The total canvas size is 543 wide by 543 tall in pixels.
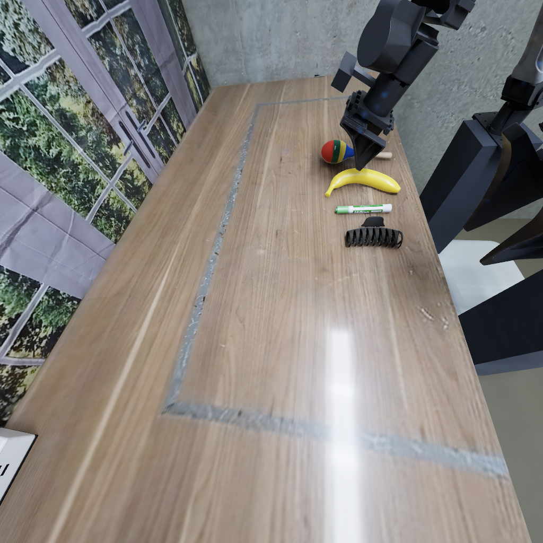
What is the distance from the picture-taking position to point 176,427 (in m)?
0.323

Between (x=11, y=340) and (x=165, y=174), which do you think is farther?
(x=165, y=174)

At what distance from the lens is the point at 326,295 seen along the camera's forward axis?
1.332 ft

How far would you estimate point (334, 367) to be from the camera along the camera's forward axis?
0.341 metres

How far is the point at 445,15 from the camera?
0.293 meters

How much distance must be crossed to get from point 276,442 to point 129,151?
28.48 inches

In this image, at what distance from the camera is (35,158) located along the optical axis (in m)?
0.371

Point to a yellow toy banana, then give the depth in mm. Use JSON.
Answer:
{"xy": [362, 176], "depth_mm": 526}

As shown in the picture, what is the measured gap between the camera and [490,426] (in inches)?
11.19

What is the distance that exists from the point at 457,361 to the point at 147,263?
0.614 metres

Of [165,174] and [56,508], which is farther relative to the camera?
[165,174]

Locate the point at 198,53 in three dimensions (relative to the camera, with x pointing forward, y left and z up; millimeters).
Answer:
(926, 316, 938)

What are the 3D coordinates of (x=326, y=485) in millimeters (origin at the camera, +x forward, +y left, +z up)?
(272, -70, -272)

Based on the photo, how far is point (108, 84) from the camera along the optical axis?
50.6 centimetres

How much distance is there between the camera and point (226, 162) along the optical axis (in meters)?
0.674

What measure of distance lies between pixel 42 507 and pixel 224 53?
4.593 feet

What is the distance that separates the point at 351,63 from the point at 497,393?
1.414 metres

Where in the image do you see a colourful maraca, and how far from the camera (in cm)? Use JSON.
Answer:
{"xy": [339, 152], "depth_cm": 56.5}

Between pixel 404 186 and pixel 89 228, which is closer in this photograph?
pixel 89 228
